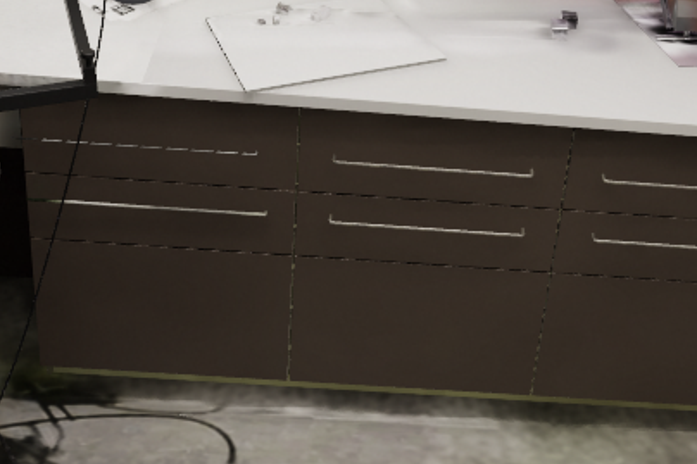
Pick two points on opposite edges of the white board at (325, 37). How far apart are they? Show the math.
True size ≈ 40.7 cm
Opposite edges: (224, 54), (408, 24)
Apparent size = √((408 - 224)² + (54 - 24)²) = 186 px
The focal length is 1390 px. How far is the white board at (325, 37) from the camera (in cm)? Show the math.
Distance = focal length × true size / apparent size = 1390 × 40.7 / 186 = 304.2 cm
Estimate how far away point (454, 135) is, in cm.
276.9
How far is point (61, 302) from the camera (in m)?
2.968
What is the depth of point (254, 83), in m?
2.691
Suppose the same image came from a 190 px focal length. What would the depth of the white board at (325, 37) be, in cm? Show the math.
Distance = focal length × true size / apparent size = 190 × 40.7 / 186 = 41.6 cm
